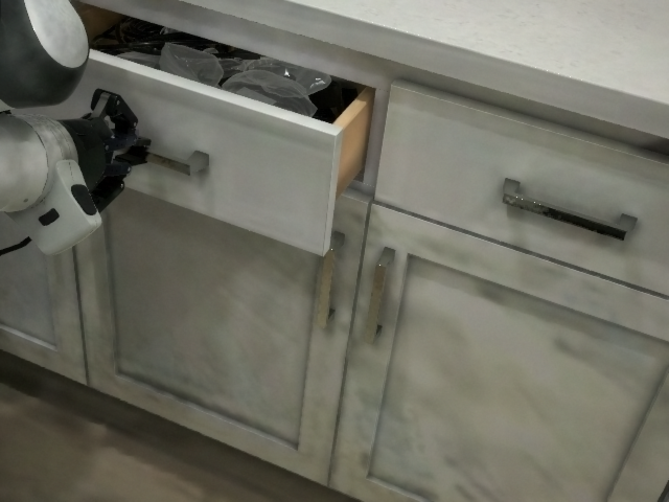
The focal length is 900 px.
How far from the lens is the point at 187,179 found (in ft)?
3.427

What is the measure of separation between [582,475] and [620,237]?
0.424m

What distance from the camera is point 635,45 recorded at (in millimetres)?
991

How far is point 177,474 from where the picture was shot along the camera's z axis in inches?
64.35

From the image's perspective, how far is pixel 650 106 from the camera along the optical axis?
900 mm

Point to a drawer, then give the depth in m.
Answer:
(457, 181), 1.058 m

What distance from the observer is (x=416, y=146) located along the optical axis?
1.055 m

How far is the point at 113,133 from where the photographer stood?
37.17 inches

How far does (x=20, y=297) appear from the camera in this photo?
1552 millimetres

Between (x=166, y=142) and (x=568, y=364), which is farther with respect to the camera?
(x=568, y=364)

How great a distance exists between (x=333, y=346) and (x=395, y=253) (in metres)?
0.208

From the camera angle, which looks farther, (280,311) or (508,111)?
(280,311)

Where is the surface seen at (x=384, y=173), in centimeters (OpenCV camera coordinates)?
(6.0, -9.4, 109.3)

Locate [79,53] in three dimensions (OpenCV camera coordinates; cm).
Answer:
(-20.2, -15.7, 71.9)

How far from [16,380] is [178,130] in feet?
3.168

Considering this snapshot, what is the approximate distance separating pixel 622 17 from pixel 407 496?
30.71 inches

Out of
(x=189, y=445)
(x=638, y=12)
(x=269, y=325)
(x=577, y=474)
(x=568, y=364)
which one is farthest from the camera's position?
(x=189, y=445)

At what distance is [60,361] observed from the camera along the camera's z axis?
159.3cm
